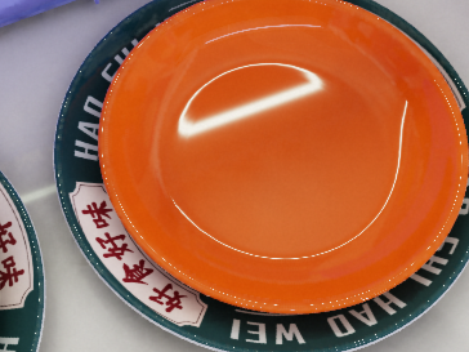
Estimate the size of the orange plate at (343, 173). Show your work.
Real size ≈ 15.1 cm
Edges: (118, 68), (448, 233)
Size in the image = √((448 - 118)² + (233 - 68)²) = 369 px
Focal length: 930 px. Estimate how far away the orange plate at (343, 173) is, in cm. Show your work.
Depth = focal length × real size / size in the image = 930 × 15.1 / 369 = 38.1 cm
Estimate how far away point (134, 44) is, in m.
0.424
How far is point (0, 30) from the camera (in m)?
0.451
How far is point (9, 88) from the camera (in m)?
0.434
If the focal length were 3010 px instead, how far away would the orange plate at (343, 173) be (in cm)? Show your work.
Depth = focal length × real size / size in the image = 3010 × 15.1 / 369 = 123.2 cm
